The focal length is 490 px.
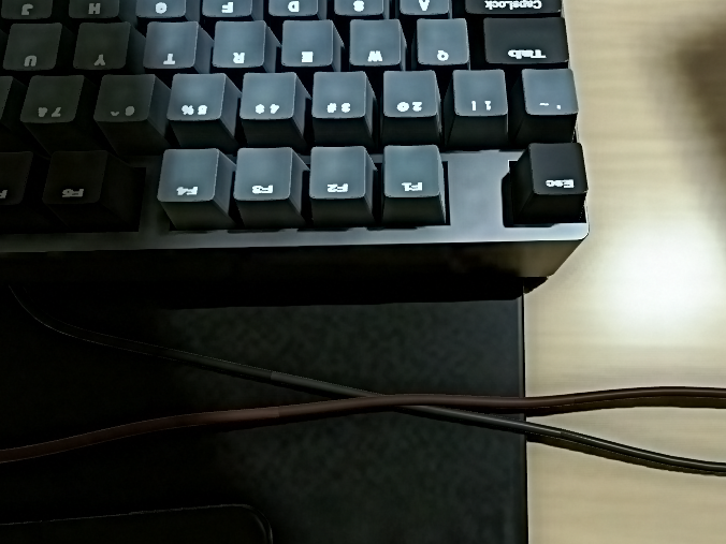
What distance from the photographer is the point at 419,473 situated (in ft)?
0.463

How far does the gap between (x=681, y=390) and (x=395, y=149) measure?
11.1 centimetres

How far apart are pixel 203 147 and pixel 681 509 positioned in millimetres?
181

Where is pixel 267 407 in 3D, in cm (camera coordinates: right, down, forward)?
(-2.9, 4.5, 15.5)

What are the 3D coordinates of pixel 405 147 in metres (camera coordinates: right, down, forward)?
(0.013, -0.030, 0.137)

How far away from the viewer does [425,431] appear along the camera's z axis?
0.477 feet

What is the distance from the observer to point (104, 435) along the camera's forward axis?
14.5cm

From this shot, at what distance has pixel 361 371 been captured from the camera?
15.5 centimetres

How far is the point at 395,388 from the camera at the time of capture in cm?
15.1

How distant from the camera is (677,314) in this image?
151 mm

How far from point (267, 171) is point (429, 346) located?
2.70 inches

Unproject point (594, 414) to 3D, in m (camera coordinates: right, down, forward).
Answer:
(0.076, 0.047, 0.143)

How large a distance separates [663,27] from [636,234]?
3.25 inches

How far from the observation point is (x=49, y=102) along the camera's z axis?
0.155 m

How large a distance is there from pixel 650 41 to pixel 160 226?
0.182 metres

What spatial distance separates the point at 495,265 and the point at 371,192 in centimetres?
4.4

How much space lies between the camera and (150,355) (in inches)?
6.53

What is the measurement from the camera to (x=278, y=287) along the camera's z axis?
0.168m
